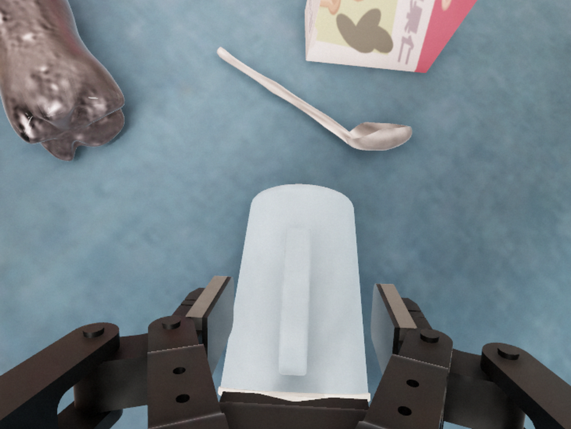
Question: Would you say the silver spoon at 386,133 is left or right of the gripper? Answer in a sentence.
Answer: Horizontally, the silver spoon at 386,133 is offset from the gripper to the right.

Question: Work out how far the gripper fingertips are from the pale blue cup at 316,258. (in inches) Answer in a sentence.
Answer: The pale blue cup at 316,258 sits 2.4 in from the gripper's fingertips.

Question: Relative to where the hand is now, is the surface at 32,52 left or right? Answer in a sentence.
Answer: Aligning the TCP with the surface at 32,52 requires a shift to the left.

Question: Relative to my gripper, is the surface at 267,386 on the left or the right? Answer in a sentence.
Answer: To grasp the surface at 267,386, the jaws have to slide left.

Question: Gripper needs to go left or right to reach the surface at 257,218? Answer in a sentence.
Answer: The lateral correction needed for the surface at 257,218 is to the left.

